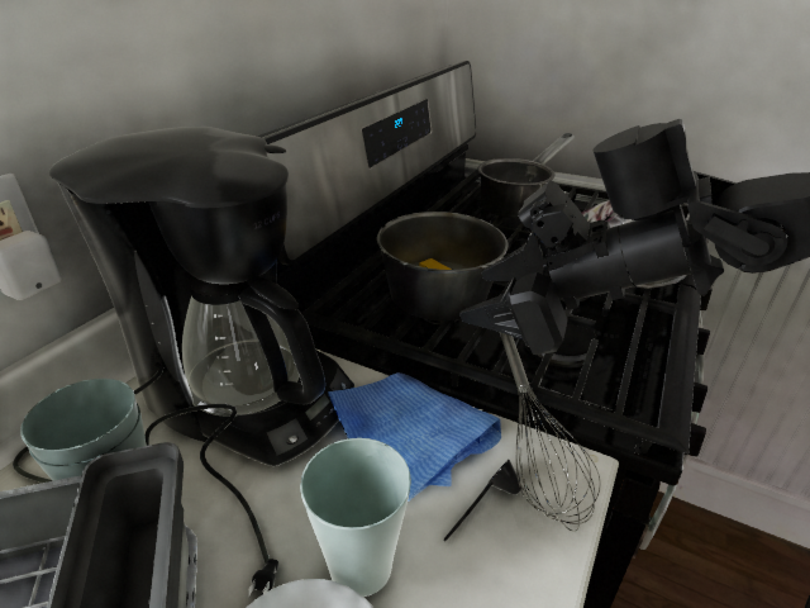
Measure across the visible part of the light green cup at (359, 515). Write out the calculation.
True size: about 8.0 cm
Edges: (303, 502), (401, 525)
Size in the image = sqrt((401 - 303)^2 + (525 - 502)^2) = 101 px
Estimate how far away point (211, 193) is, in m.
0.466
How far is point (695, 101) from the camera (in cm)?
113.7
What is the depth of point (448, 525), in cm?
53.3
